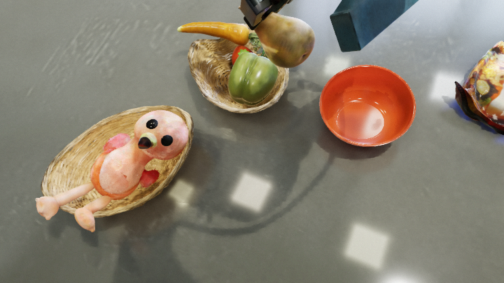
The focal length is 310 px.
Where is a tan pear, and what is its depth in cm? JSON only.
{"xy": [284, 39], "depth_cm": 39.6}
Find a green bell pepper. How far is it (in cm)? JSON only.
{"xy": [254, 75], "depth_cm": 49.8}
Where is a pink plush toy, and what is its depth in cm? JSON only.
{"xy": [147, 144], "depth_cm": 41.6}
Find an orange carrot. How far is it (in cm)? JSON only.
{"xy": [207, 27], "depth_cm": 58.1}
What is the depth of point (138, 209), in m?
0.489
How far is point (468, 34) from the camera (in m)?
0.581
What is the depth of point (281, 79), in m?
0.544
